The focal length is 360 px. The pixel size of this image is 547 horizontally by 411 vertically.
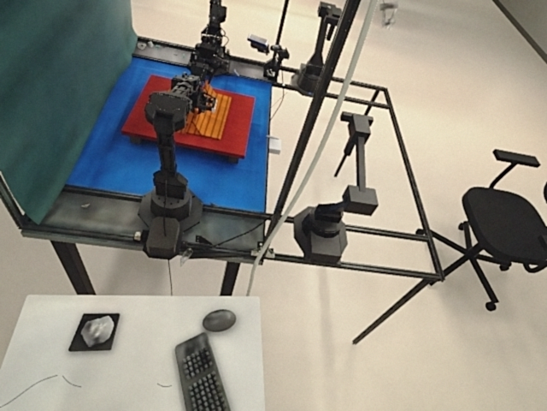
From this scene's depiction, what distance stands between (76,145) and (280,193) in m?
0.841

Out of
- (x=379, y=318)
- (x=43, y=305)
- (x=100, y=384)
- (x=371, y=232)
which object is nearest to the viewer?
(x=100, y=384)

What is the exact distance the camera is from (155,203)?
1.139m

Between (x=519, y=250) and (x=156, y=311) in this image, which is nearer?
(x=156, y=311)

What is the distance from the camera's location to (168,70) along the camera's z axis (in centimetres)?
176.1

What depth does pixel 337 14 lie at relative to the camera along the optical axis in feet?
4.928

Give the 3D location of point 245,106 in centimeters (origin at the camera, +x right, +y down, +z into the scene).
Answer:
(-12.3, -43.7, 159.3)

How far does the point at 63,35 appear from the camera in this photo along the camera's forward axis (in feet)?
3.728

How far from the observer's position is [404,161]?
169.9 cm

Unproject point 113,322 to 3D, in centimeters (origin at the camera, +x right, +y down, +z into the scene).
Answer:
(-44.6, 32.5, 100.2)

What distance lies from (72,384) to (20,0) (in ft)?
3.177

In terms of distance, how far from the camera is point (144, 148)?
141.6cm

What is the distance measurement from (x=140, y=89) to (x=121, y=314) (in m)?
1.045

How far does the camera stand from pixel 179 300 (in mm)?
1087

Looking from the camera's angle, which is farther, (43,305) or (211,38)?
(211,38)

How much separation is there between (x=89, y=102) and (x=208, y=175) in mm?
541

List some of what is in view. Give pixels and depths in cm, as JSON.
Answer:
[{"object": "mouse", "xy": [209, 321], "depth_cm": 104.3}, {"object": "keyboard", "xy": [191, 366], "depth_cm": 96.3}, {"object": "board", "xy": [237, 120], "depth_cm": 152.3}]

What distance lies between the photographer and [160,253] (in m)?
1.100
